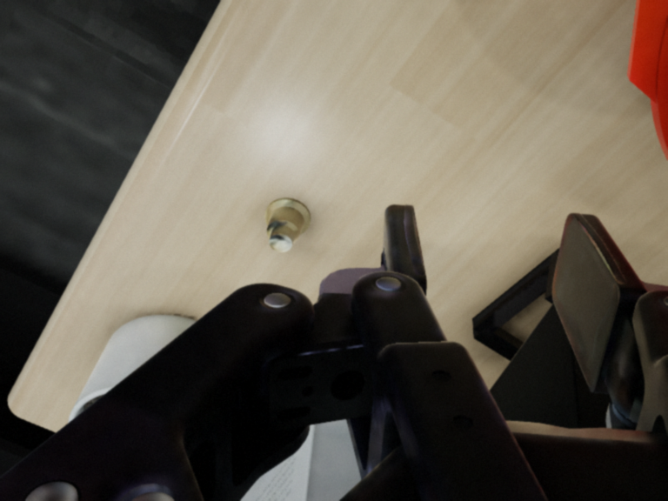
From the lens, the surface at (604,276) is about 14 centimetres away.
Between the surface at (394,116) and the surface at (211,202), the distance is 9 centimetres.
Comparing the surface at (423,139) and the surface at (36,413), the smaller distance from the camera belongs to the surface at (423,139).
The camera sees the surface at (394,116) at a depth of 30 centimetres.
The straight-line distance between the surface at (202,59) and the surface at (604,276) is 20 centimetres.
